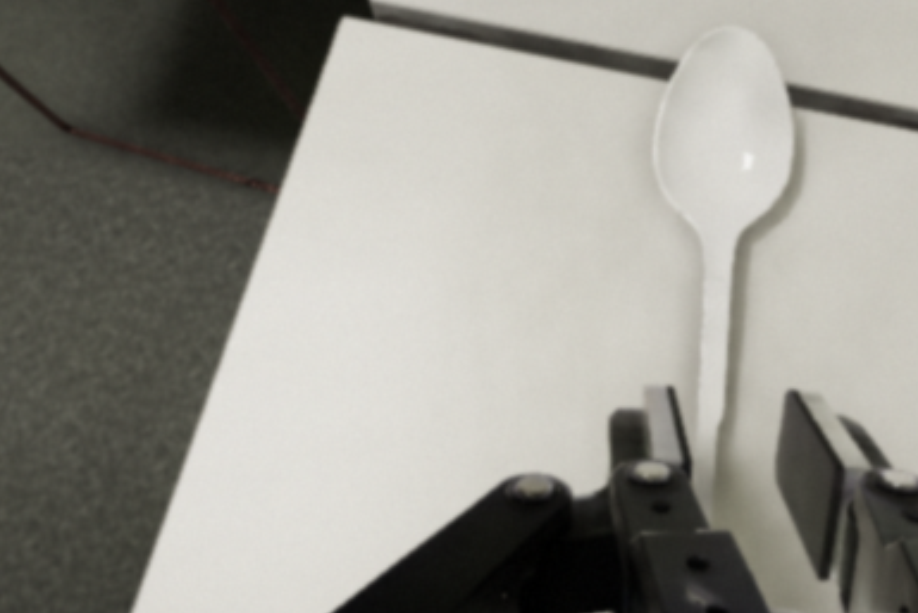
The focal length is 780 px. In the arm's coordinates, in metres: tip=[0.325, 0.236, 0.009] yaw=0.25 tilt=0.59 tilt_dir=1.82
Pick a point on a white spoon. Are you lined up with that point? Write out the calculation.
White spoon: at (733, 96)
Spot straight below the gripper: (703, 442)
Gap right in the picture ≈ 0.008 m
Gap up in the picture ≈ 0.095 m
Picture right, in the arm's axes = (cos(yaw), sin(yaw)) = (cos(0.25), sin(0.25)) = (0.969, 0.247)
Picture up, in the arm's axes = (-sin(yaw), cos(yaw)) = (-0.247, 0.969)
Move = gap right × picture right + gap up × picture up = 0.008 × (0.969, 0.247) + 0.095 × (-0.247, 0.969) = (-0.016, 0.094) m
Target = tip + move = (0.325, 0.236) + (-0.016, 0.094) = (0.309, 0.330) m
Distance to move = √((-0.016)² + 0.094²) = 0.095 m
Lined up (within 0.02 m)? 0.095 ≥ 0.02, so no
